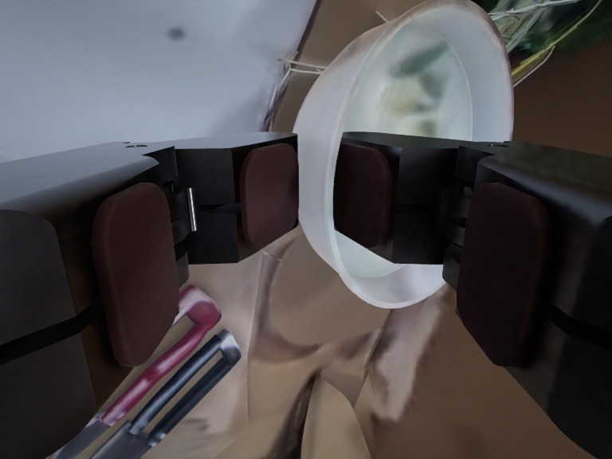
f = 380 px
Prompt: What's the distance from my viewpoint to the red handled thread snips @ (191, 304)?
Response: 174 millimeters

Prompt: The white bowl @ (335, 96) and the black handled thread snips @ (115, 446): which of them is farther from the lens?
Response: The black handled thread snips

Prompt: Which one's further back, point (170, 300) or point (182, 288)?
Response: Point (182, 288)

Prompt: What's the depth of point (465, 202) in this frame?
Response: 91 millimeters

Prompt: delta depth point (196, 323) vs point (100, 154)?
Response: 98 millimeters

Prompt: how far away is point (443, 51) from the camera in this shot
Response: 168 millimeters

Prompt: Depth to point (111, 288), please.
Response: 56 millimeters

